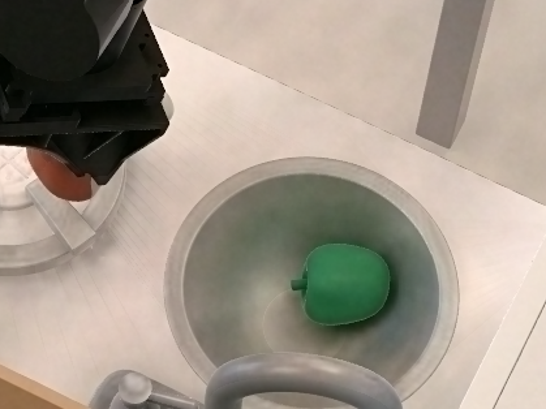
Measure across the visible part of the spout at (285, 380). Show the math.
Actual size: about 8.7 cm
Endpoints: (208, 380), (387, 380)
Size in pixels = 387 - 208 = 179 px
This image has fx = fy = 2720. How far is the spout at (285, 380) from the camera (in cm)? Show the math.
Distance = focal length * actual size / size in pixels = 2720 * 8.7 / 179 = 132.2 cm
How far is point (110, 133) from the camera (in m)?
1.35
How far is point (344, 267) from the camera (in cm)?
151.8
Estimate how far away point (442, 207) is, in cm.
152.2
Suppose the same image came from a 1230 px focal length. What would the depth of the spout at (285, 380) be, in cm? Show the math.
Distance = focal length * actual size / size in pixels = 1230 * 8.7 / 179 = 59.8 cm
